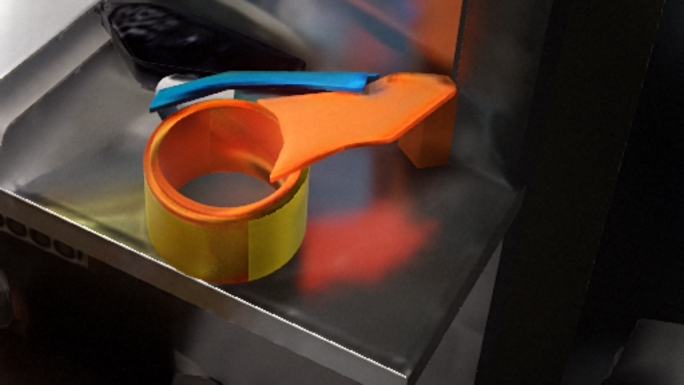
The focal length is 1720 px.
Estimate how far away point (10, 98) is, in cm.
96.4
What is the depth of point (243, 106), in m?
0.939
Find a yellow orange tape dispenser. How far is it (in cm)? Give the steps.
Location: (213, 243)
Opposite edges: (300, 72), (300, 245)
Size in the image = 245 − 72 = 173 px
Actual size ≈ 9.5 cm
Distance from the camera = focal length × actual size ÷ size in the image = 1720 × 9.5 ÷ 173 = 94.5 cm
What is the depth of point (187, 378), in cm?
133.1
